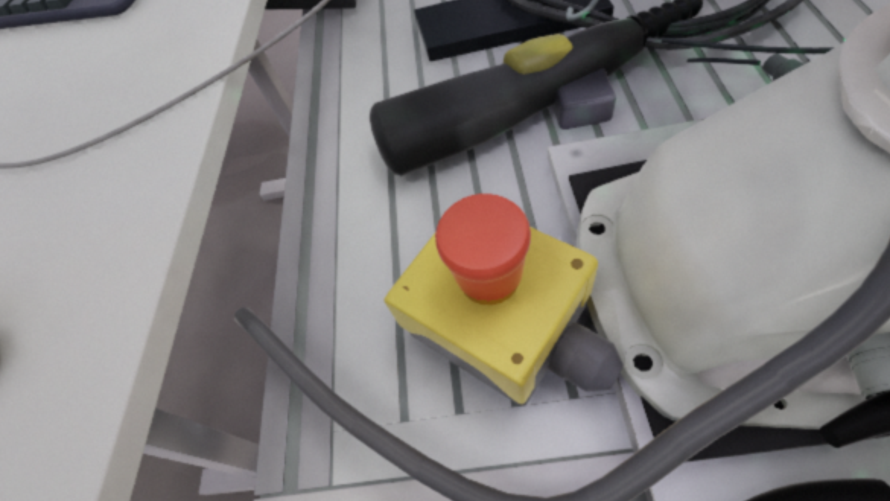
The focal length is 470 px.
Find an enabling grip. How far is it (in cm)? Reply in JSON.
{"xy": [559, 84], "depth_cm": 32.7}
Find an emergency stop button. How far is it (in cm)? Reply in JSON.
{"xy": [510, 287], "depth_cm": 20.1}
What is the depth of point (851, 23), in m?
0.34
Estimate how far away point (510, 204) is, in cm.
19.0
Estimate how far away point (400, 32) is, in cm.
43.0
